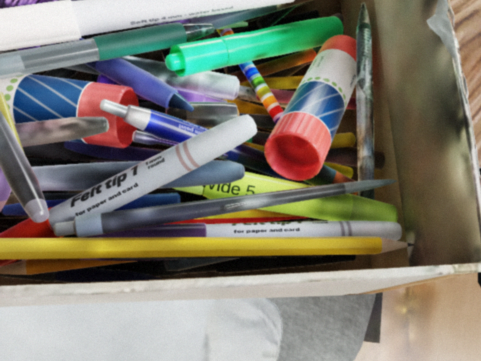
Input: Report the longest visible dimension of the white marker @ (180, 158).
Output: 89mm.
Input: Given the pen @ (364, 151) and the white marker @ (180, 158), return the one closer to the camera.
Output: The white marker.
Input: Depth check: which is nearer the camera, the long white marker @ (107, 19) or the long yellow pencil @ (105, 248)?
Output: The long yellow pencil.
Input: Please work out how wide the white marker @ (180, 158) is.
Output: 12mm.
Input: Measure the width of the glue stick @ (332, 91) from the image.
Output: 25mm.
